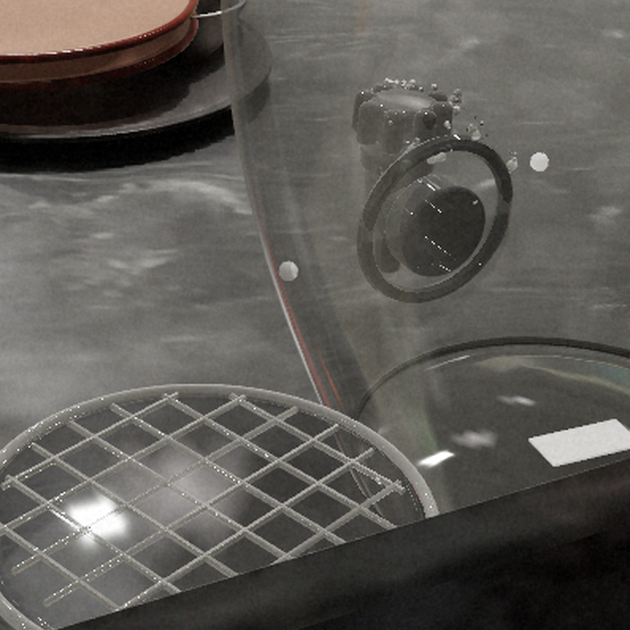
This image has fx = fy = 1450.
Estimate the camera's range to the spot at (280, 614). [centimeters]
25.8 cm

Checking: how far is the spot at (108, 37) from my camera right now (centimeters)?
67.7 cm

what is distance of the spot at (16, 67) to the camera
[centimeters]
71.0 cm

